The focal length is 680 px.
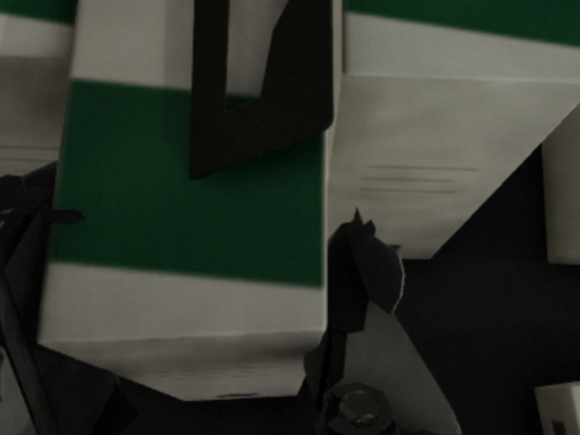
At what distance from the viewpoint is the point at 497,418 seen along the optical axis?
9.85 inches

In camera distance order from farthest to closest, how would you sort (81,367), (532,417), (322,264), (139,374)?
(532,417), (139,374), (81,367), (322,264)

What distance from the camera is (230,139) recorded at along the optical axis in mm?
102

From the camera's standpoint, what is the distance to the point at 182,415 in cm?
25.1

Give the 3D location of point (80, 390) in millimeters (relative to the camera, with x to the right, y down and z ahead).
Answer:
(-37, 31, 121)

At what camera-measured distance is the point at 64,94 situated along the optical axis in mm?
132

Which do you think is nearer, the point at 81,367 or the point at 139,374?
the point at 81,367

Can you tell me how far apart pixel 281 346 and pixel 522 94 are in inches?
2.43

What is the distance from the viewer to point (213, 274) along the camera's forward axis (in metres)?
0.099

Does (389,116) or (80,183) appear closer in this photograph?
(80,183)

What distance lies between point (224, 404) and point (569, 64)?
0.595ft

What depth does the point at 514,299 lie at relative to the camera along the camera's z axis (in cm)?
26.2

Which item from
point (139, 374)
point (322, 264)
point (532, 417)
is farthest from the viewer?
point (532, 417)

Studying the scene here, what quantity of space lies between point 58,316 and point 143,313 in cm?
1.2

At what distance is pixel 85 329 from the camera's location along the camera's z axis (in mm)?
97

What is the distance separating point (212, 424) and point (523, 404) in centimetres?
11.6

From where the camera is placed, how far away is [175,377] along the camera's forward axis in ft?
0.507

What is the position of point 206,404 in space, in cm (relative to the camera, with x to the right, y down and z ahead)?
(-3.1, 6.9, 25.2)

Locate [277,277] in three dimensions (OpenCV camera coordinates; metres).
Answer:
(-0.002, 0.009, 0.099)

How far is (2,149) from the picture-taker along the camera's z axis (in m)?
0.165

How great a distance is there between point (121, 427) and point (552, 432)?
0.530ft

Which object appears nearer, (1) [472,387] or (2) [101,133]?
(2) [101,133]

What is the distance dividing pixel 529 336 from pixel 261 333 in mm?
190
